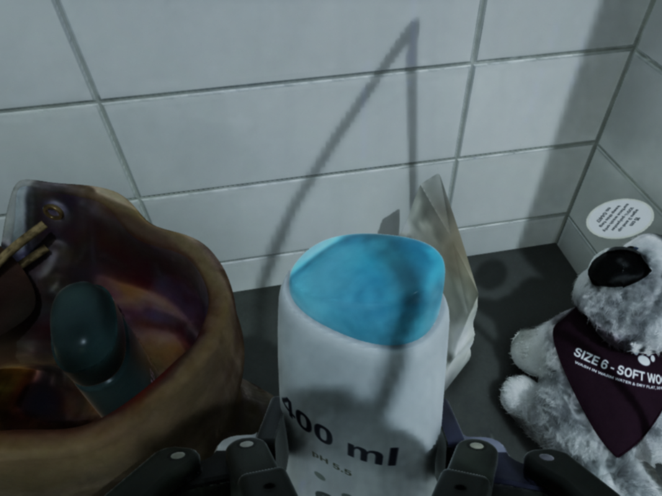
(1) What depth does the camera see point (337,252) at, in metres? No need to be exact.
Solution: 0.13 metres.
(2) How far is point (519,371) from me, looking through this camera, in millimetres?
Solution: 365 millimetres.
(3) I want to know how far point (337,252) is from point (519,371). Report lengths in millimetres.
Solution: 285 millimetres.
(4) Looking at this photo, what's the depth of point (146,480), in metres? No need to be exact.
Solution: 0.13 metres.
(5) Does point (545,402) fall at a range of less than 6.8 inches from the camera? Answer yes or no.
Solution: No.
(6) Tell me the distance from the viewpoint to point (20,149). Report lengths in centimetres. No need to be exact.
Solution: 31 centimetres.
